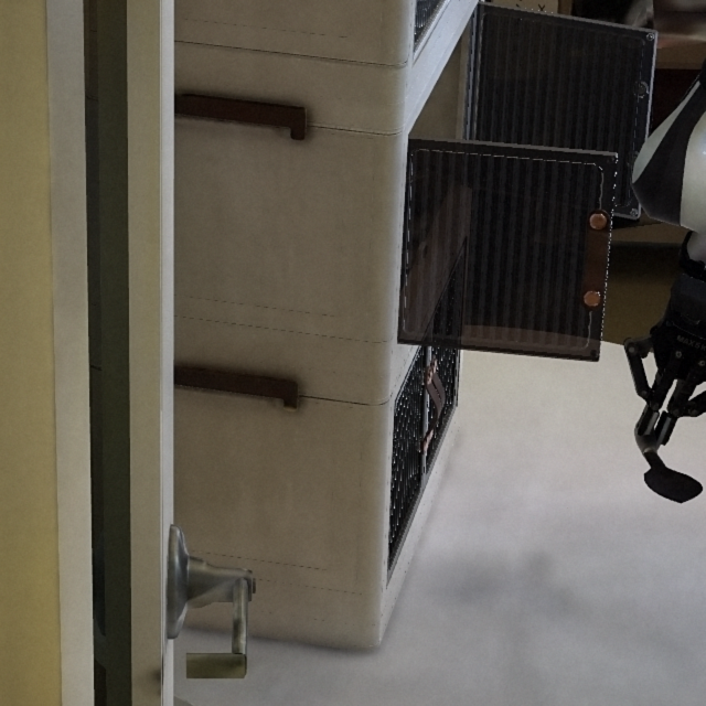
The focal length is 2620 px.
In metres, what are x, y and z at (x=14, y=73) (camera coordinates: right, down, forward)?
(-0.134, -0.111, 1.037)

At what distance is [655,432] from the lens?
8.683 ft

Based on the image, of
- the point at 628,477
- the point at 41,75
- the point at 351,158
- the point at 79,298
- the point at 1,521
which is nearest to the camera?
the point at 41,75

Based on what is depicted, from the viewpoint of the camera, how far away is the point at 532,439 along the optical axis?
291.6 cm

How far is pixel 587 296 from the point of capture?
2366 mm

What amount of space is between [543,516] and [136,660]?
2.649ft

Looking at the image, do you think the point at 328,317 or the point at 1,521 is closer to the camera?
the point at 1,521

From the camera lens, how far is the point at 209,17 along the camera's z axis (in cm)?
227.0

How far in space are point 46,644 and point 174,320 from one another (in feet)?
4.131

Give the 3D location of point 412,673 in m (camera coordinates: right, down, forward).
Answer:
(0.056, 0.304, 2.493)

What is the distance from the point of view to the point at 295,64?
7.453 ft

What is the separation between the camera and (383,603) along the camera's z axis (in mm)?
2525

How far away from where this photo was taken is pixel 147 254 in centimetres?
189.4

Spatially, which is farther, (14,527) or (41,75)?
(14,527)

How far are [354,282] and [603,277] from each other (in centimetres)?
22.3

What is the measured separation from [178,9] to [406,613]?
26.34 inches

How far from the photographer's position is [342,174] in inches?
90.79
